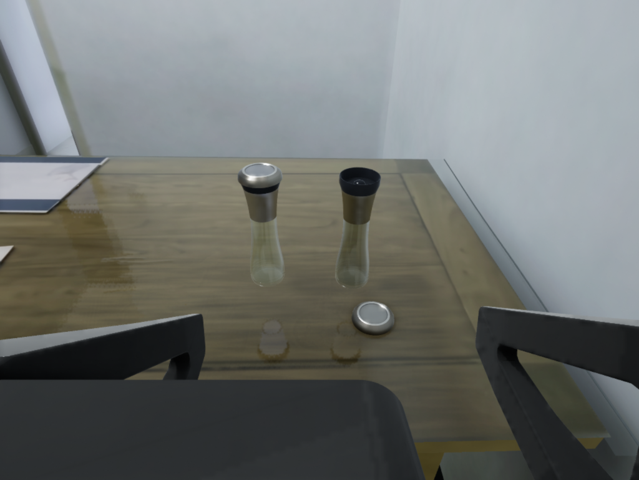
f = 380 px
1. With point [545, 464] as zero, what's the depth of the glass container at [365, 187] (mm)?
The distance from the camera to the glass container at [365, 187] exceeds that to point [545, 464] by 438 mm.
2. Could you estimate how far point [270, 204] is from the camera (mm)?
Along the camera's viewing axis, point [270, 204] is 559 mm out.
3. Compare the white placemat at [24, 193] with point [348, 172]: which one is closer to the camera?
From the camera's viewpoint, the closer of the white placemat at [24, 193] and point [348, 172] is point [348, 172].
